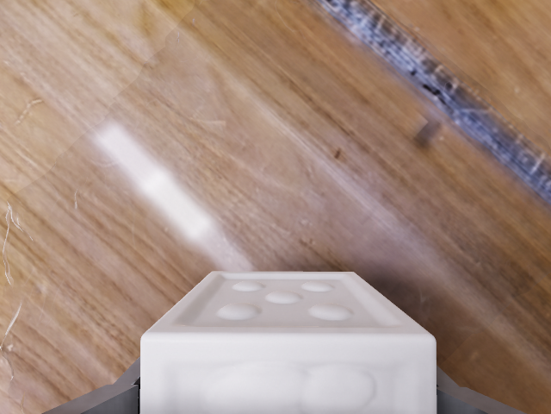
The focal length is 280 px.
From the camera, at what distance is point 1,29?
0.166 metres

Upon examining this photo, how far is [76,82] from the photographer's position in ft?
0.541

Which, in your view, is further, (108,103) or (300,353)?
(108,103)

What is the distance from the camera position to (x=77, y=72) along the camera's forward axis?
165 millimetres

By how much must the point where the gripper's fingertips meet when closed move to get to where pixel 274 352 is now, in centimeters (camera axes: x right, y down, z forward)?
(-0.3, -2.6, -3.5)

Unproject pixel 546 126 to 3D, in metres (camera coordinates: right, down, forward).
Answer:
(0.161, -0.048, 0.164)

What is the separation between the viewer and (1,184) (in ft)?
0.538

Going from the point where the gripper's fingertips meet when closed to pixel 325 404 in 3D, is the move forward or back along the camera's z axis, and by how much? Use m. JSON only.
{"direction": "back", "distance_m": 0.035}

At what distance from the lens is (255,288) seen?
83 millimetres

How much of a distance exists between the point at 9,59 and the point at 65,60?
0.112ft

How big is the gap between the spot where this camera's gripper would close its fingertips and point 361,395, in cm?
4.1

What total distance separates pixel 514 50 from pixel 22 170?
0.989ft

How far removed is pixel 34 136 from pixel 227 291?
16.8 cm

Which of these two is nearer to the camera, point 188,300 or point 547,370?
point 188,300

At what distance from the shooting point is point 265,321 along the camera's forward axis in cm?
5.9

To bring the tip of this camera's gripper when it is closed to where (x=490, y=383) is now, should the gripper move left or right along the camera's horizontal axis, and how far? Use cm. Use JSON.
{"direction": "right", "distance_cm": 12.3}

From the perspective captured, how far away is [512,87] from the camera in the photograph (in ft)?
0.539

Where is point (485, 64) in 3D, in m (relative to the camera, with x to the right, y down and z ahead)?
(0.125, -0.085, 0.164)

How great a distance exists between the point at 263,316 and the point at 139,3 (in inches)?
7.73

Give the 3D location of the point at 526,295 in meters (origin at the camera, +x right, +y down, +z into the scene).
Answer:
(0.147, 0.052, 0.162)

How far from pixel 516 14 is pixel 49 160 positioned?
0.292 m

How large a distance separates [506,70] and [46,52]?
275mm

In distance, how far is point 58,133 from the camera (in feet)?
0.540

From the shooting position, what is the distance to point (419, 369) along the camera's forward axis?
49mm
